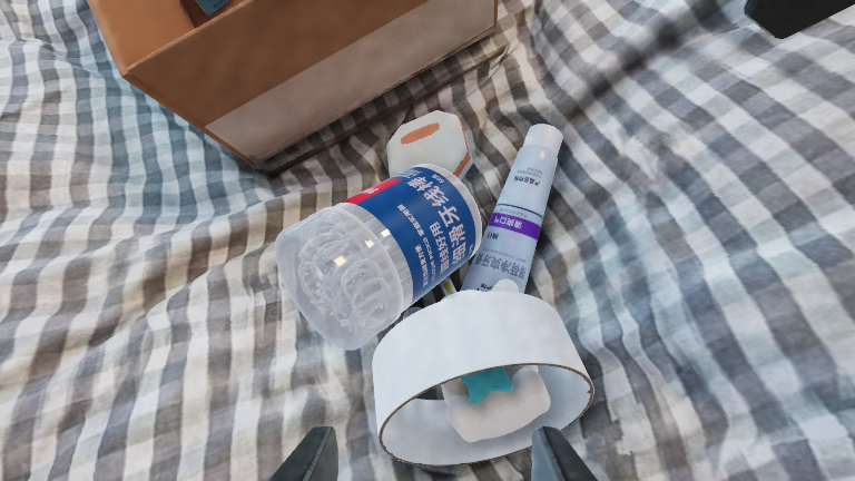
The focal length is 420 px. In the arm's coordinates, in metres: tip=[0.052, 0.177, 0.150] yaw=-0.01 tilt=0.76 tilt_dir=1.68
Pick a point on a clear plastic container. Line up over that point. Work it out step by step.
Clear plastic container: pixel (434, 214)
Spot straight below the gripper: (451, 411)
Gap right in the image: about -0.010 m
Gap up in the image: about 0.086 m
Image right, in the arm's axes = (cos(yaw), sin(yaw)) = (cos(-0.01), sin(-0.01)) = (1.000, -0.010)
Image up, in the arm's axes = (-sin(yaw), cos(yaw)) = (0.010, 1.000)
Move = gap right * image right + gap up * image up = -0.010 * (1.000, -0.010) + 0.086 * (0.010, 1.000) = (-0.009, 0.086) m
New position = tip + move = (0.052, 0.177) + (-0.009, 0.086) = (0.043, 0.263) m
Length of the move = sqrt((-0.009)^2 + 0.086^2) = 0.086 m
Lined up to begin with (within 0.02 m)? 0.086 >= 0.02, so no
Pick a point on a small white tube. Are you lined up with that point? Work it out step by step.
Small white tube: pixel (513, 217)
Spot straight below the gripper: (451, 411)
Gap right in the image: about 0.030 m
Gap up in the image: about 0.094 m
Image right, in the arm's axes = (cos(yaw), sin(yaw)) = (cos(-0.01), sin(-0.01)) = (1.000, -0.010)
Image up, in the arm's axes = (-sin(yaw), cos(yaw)) = (0.010, 1.000)
Move = gap right * image right + gap up * image up = 0.030 * (1.000, -0.010) + 0.094 * (0.010, 1.000) = (0.031, 0.094) m
New position = tip + move = (0.052, 0.177) + (0.031, 0.094) = (0.083, 0.271) m
Length of the move = sqrt(0.031^2 + 0.094^2) = 0.099 m
Lined up (within 0.02 m)? 0.099 >= 0.02, so no
